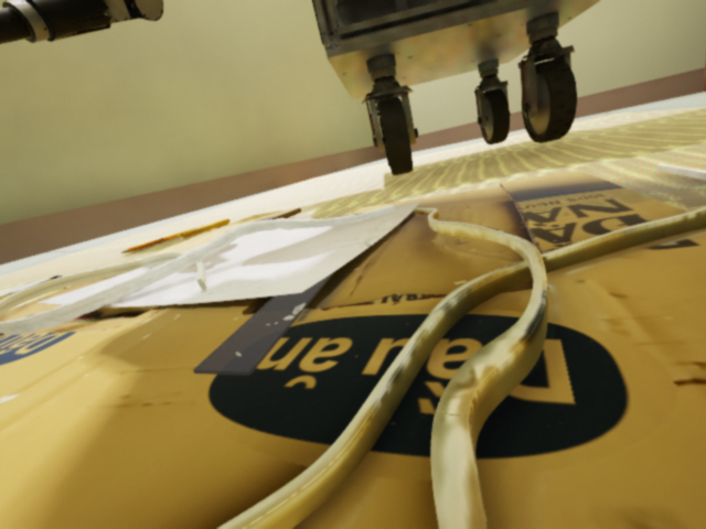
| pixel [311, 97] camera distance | 204.7 centimetres |
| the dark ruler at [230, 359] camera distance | 14.3 centimetres |
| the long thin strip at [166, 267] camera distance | 29.2 centimetres |
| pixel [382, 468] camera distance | 7.9 centimetres |
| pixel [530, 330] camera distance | 8.9 centimetres |
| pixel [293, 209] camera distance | 62.2 centimetres |
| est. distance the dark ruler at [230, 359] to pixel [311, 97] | 217.4 centimetres |
